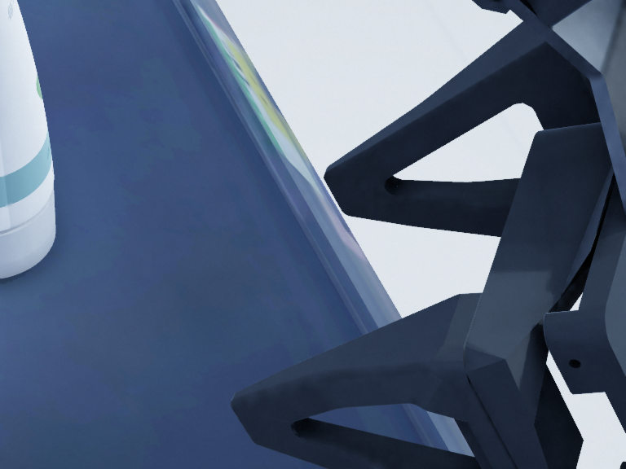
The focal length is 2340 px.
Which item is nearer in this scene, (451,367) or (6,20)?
(451,367)

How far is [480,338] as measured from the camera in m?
0.461

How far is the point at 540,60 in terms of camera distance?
52.9 centimetres

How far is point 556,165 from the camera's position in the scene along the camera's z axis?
19.36 inches

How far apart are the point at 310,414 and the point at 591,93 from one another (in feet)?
0.328

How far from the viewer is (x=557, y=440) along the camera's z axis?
48.2 centimetres

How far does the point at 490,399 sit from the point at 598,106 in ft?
0.203

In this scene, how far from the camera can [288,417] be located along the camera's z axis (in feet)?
1.685

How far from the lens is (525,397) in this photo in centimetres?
46.1

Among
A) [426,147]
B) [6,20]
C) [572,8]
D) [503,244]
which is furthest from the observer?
[6,20]

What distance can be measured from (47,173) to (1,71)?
0.054 metres

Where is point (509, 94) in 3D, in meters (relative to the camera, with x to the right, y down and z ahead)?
(0.045, -0.032, 0.538)

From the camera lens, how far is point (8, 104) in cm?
61.6

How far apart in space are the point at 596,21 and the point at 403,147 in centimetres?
10.3

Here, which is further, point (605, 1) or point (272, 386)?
point (272, 386)

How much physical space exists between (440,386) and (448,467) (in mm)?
49

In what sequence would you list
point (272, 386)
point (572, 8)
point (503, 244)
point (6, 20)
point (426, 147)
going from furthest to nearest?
point (6, 20) > point (426, 147) > point (272, 386) > point (503, 244) > point (572, 8)

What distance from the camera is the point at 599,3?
466mm

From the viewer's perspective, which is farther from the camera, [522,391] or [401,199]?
[401,199]

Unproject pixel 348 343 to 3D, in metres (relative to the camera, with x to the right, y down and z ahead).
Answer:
(0.008, 0.023, 0.496)

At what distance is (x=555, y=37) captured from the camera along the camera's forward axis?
1.487ft

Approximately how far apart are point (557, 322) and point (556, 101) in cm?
9.2

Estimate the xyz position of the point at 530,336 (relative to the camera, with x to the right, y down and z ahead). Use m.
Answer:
(0.043, 0.020, 0.460)
